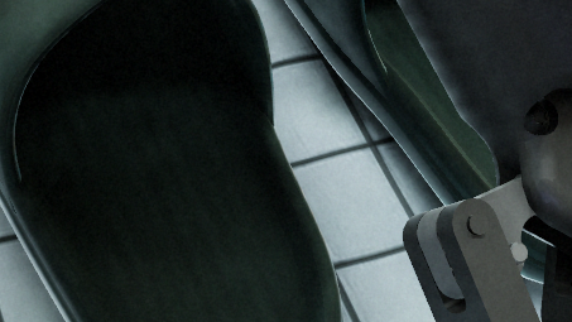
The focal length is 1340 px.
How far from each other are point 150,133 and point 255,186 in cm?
4.5

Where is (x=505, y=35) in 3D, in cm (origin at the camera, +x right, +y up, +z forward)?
(5.0, 2.9, 30.6)

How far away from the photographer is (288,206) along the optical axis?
46.2 centimetres

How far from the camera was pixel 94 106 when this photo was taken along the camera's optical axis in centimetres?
49.1

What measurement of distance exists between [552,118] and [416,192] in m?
0.186

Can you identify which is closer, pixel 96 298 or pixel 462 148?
pixel 96 298

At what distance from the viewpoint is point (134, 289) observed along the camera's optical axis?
0.446 metres

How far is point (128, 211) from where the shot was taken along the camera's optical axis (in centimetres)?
46.5

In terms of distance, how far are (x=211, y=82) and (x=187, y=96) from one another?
0.011 m

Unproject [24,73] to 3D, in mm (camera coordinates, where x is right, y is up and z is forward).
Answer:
(-87, 29, 449)

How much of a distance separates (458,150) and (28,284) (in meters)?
0.159

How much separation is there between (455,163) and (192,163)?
9.4 cm

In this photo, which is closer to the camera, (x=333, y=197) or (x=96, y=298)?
(x=96, y=298)

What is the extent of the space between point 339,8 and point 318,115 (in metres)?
0.044

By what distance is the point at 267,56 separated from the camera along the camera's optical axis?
48.0 cm

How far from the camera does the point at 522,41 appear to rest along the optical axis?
304 millimetres

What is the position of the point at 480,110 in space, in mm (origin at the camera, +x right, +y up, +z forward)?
(47, 12, 321)

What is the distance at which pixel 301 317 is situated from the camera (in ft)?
1.451

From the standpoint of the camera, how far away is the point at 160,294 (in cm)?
44.6

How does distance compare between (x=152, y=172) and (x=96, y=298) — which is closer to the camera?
(x=96, y=298)

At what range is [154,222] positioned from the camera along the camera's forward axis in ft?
1.520
